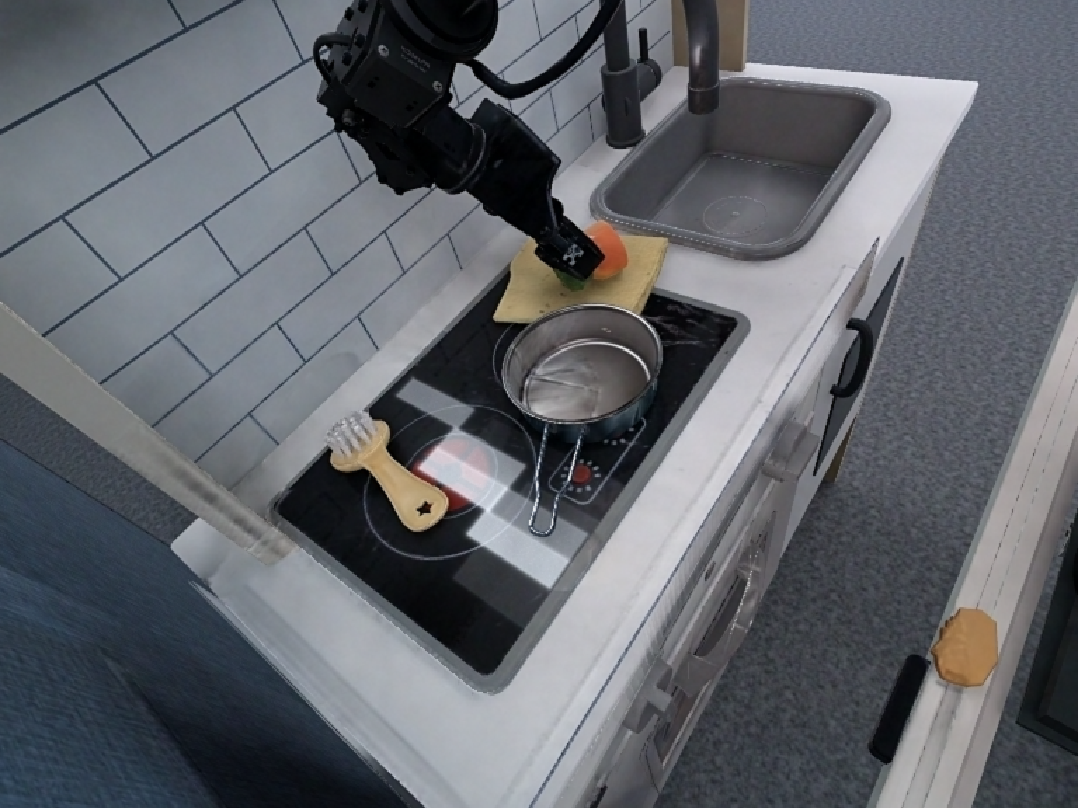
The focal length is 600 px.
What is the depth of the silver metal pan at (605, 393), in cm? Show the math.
True span ≈ 8.1 cm
Opposite edges: (503, 360), (606, 440)
Span in pixels = √((606 − 503)² + (440 − 360)²) = 130 px
Distance = focal length × true span / span in pixels = 600 × 8.1 / 130 = 37.4 cm
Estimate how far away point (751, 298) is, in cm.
41.0
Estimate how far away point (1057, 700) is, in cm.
22.8
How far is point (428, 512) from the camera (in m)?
0.352
